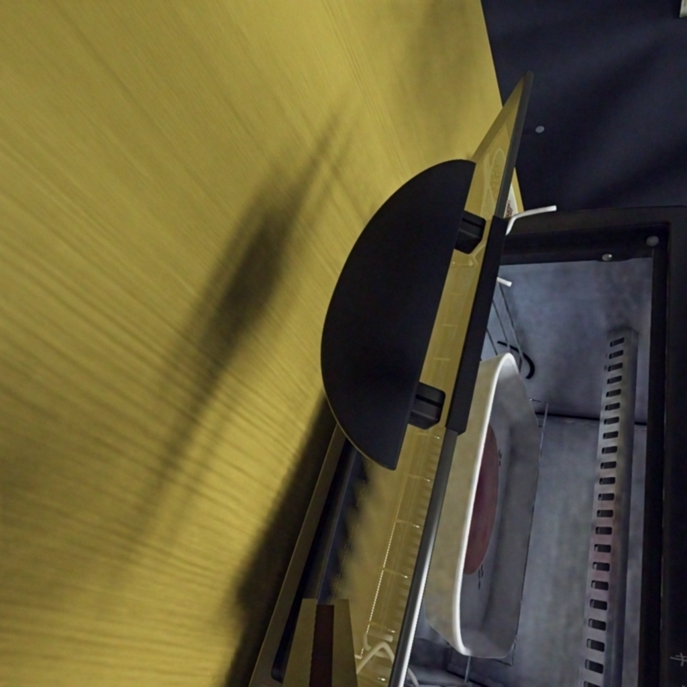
the point at <111, 200> relative offset (hand frame) = Left: 0.082m; up: 0.125m; forward: 0.061m
the point at <15, 313> side relative to gripper (left/right) = Left
fingertips to the point at <91, 221> = Left: 0.086m; up: 0.117m; forward: 0.054m
gripper advance to level with the point at <15, 313> = 0.032m
